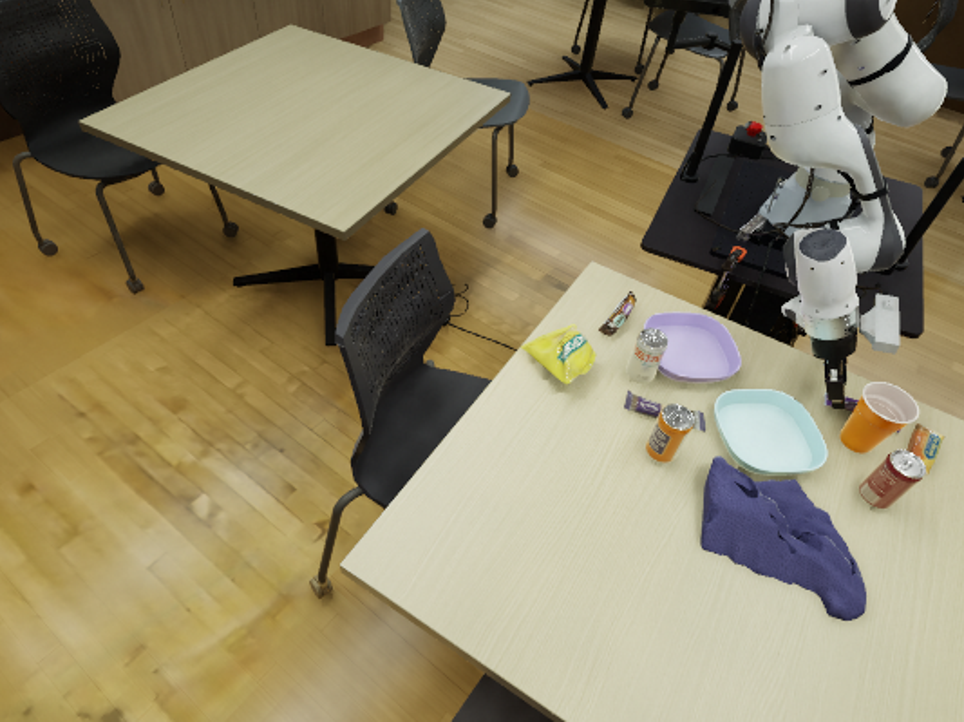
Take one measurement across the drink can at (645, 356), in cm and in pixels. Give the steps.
Real size ≈ 11.0 cm
Edges: (636, 381), (657, 329)
Size in pixels = √((657 - 636)² + (381 - 329)²) = 56 px
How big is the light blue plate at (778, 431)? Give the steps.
Real size ≈ 19.4 cm
Edges: (719, 432), (820, 432)
Size in pixels = 820 - 719 = 101 px
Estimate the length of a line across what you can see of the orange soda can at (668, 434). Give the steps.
Real size ≈ 10.8 cm
Edges: (656, 459), (683, 405)
Size in pixels = √((683 - 656)² + (459 - 405)²) = 60 px
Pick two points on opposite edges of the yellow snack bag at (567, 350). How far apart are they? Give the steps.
Real size ≈ 9.9 cm
Edges: (542, 367), (585, 338)
Size in pixels = √((585 - 542)² + (367 - 338)²) = 52 px
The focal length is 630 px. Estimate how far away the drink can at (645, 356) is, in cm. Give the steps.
Distance = focal length × real size / size in pixels = 630 × 11.0 / 56 = 123.8 cm
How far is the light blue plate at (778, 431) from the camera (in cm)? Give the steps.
Distance = focal length × real size / size in pixels = 630 × 19.4 / 101 = 121.0 cm
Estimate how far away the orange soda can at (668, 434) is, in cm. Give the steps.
Distance = focal length × real size / size in pixels = 630 × 10.8 / 60 = 113.4 cm
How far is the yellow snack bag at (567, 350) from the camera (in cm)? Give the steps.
Distance = focal length × real size / size in pixels = 630 × 9.9 / 52 = 119.9 cm
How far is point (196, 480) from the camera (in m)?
1.830
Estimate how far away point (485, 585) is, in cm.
95.0
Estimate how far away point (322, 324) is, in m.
2.300
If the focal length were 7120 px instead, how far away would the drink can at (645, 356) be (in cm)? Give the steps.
Distance = focal length × real size / size in pixels = 7120 × 11.0 / 56 = 1398.6 cm
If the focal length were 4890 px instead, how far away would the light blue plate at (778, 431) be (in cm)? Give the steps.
Distance = focal length × real size / size in pixels = 4890 × 19.4 / 101 = 939.3 cm
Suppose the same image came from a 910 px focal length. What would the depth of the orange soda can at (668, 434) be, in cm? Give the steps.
Distance = focal length × real size / size in pixels = 910 × 10.8 / 60 = 163.8 cm
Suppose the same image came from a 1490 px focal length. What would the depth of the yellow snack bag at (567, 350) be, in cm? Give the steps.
Distance = focal length × real size / size in pixels = 1490 × 9.9 / 52 = 283.7 cm
